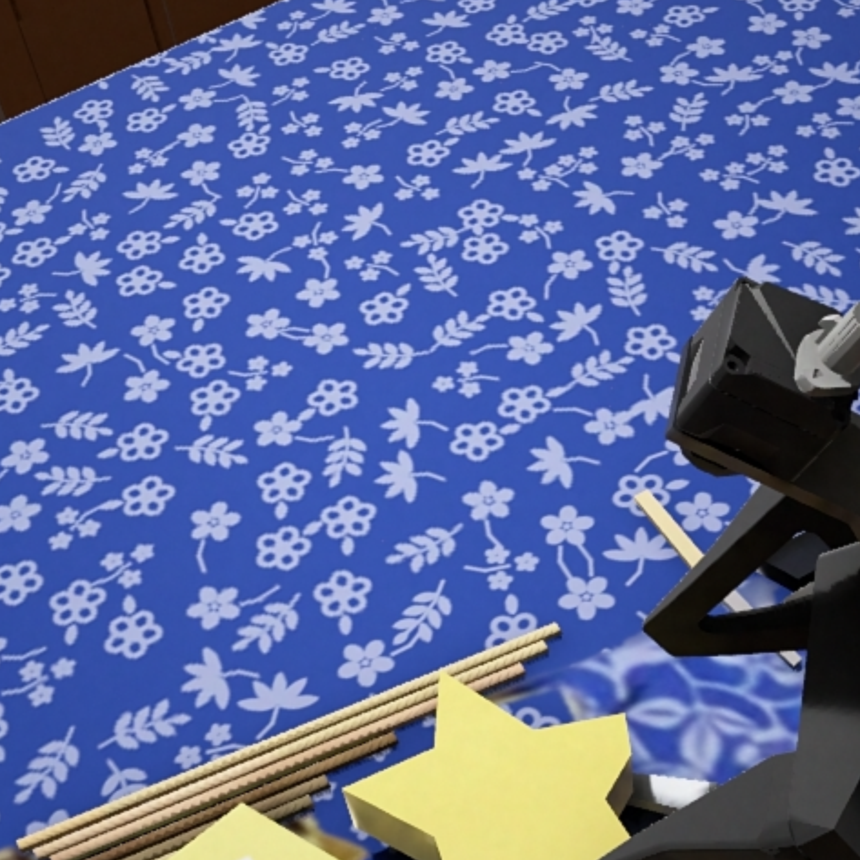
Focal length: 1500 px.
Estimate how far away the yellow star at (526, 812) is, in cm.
41.2
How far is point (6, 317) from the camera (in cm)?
61.2
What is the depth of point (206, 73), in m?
0.722
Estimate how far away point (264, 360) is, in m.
0.578
